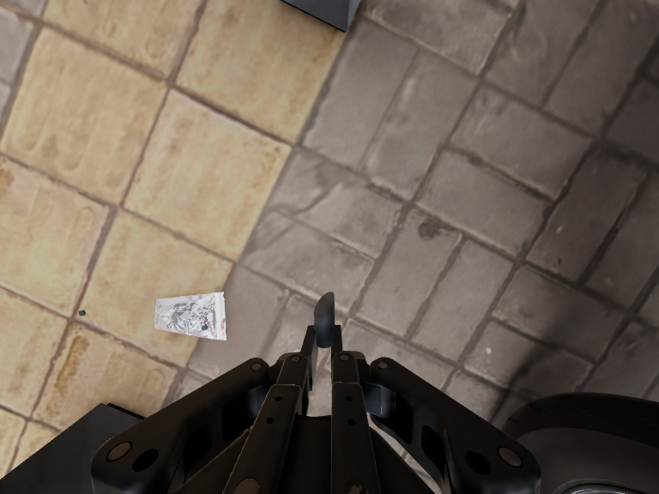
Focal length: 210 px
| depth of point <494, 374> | 343 millimetres |
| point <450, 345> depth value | 339 millimetres |
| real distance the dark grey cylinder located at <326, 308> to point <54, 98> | 508 millimetres |
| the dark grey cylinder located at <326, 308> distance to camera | 138 millimetres |
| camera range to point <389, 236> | 323 millimetres |
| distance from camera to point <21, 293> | 333 millimetres |
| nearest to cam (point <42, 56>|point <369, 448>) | Point <369, 448> |
